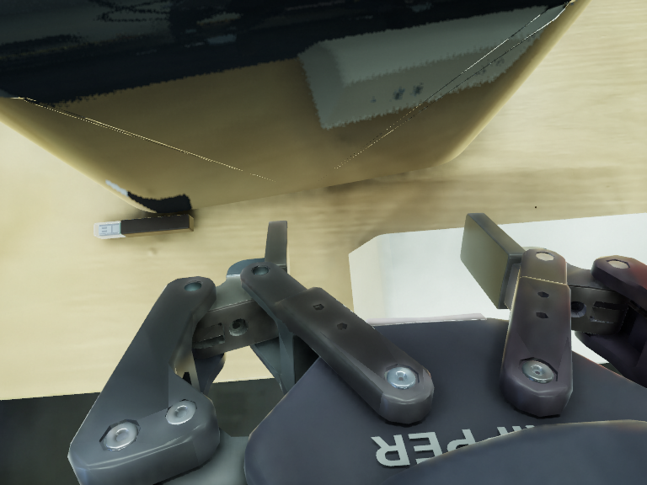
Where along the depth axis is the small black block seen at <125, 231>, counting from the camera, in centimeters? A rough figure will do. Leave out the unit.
26
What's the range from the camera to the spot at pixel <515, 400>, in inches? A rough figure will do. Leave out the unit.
3
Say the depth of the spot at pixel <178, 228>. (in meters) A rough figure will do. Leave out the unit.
0.26
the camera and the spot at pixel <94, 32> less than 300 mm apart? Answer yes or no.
Yes.
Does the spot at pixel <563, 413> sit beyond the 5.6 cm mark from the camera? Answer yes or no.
Yes.
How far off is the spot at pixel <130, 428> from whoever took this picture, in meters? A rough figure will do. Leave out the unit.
0.07
